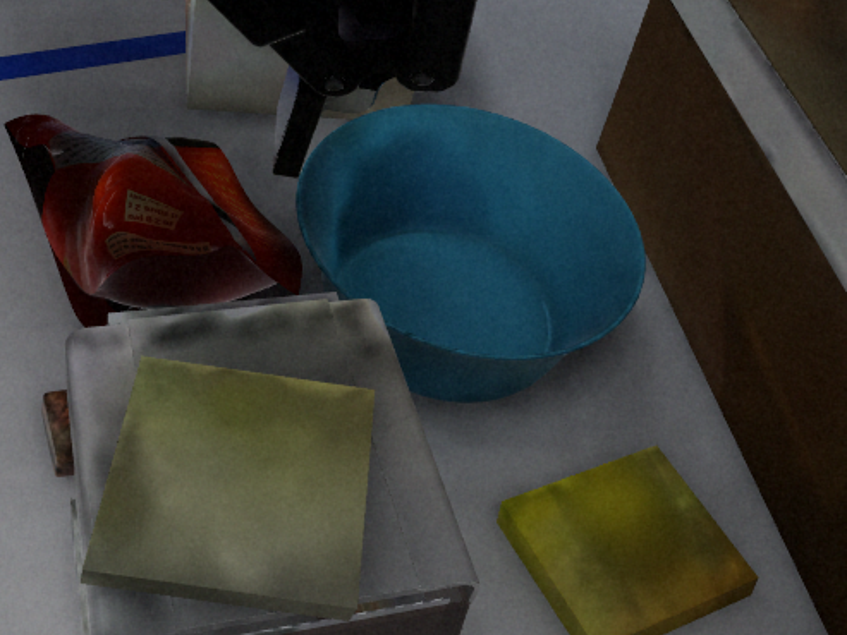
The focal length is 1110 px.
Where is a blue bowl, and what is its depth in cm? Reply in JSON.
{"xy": [533, 284], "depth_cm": 61.8}
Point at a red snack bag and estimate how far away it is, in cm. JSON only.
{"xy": [136, 234], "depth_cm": 50.6}
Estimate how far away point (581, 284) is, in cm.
58.4
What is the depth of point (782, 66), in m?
0.538
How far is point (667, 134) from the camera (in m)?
0.620
